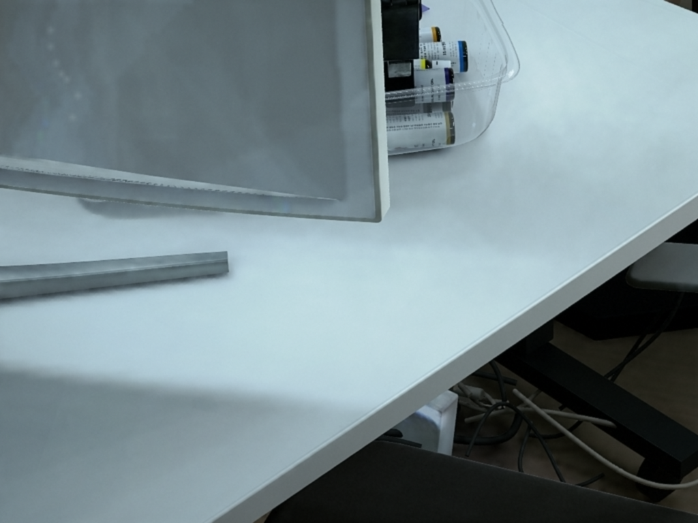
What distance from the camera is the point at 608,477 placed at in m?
2.10

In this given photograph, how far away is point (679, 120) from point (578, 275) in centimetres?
20.3

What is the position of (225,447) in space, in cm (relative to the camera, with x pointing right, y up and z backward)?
(-7.2, -10.8, -107.1)

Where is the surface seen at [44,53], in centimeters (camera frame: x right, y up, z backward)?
(-16.7, 11.4, -101.2)

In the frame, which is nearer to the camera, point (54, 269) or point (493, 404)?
point (54, 269)

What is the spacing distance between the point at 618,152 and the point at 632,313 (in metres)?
1.01

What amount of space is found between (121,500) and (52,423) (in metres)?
0.08

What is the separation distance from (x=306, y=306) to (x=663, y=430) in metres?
0.94

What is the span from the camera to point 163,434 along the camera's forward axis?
3.553ft

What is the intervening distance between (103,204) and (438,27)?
30.5cm

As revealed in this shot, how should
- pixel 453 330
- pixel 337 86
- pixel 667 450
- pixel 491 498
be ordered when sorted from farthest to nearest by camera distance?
pixel 667 450, pixel 491 498, pixel 453 330, pixel 337 86

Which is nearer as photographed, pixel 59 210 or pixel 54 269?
pixel 54 269

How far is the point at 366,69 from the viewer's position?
3.320 ft

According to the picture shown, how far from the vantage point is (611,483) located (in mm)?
2096

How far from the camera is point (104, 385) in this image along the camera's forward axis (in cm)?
112.3

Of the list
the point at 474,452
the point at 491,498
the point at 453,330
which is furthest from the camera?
the point at 474,452

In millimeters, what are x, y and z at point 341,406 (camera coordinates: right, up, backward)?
(-5, -86, -1095)

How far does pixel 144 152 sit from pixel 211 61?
0.239 ft

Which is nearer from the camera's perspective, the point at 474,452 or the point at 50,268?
the point at 50,268

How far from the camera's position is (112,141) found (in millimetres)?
1045

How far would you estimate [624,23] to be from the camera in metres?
1.45

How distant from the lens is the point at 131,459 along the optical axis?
106.7cm

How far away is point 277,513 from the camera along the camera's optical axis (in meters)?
1.41
